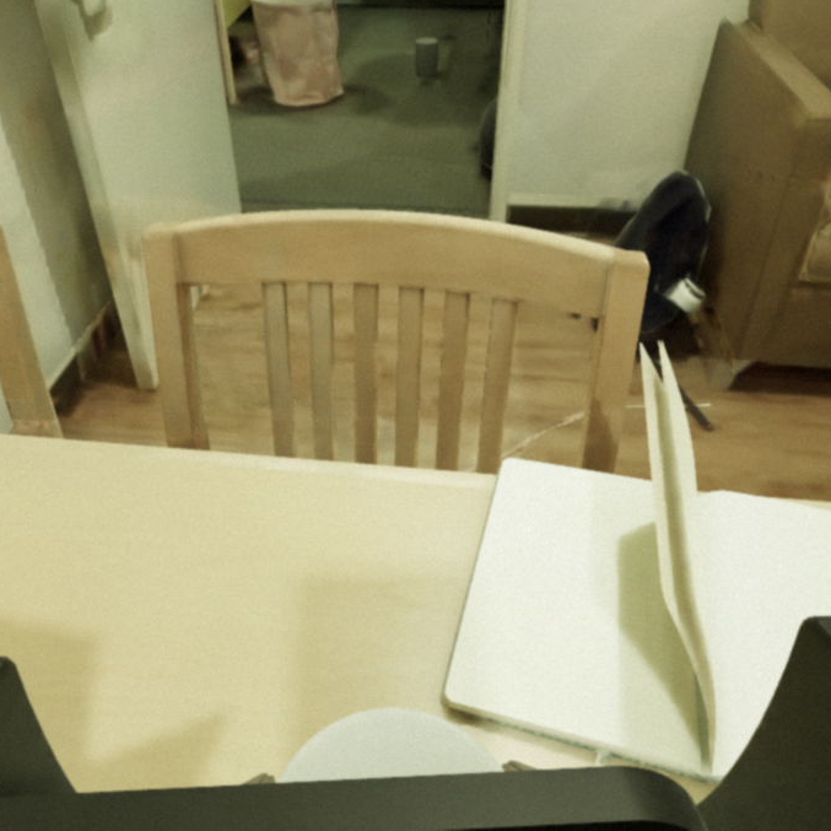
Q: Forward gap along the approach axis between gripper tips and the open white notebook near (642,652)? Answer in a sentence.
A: I'd say 25.7 cm.
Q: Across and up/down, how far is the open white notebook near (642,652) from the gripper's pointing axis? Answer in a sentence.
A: The gripper should go 17.0 cm right and 19.8 cm down.
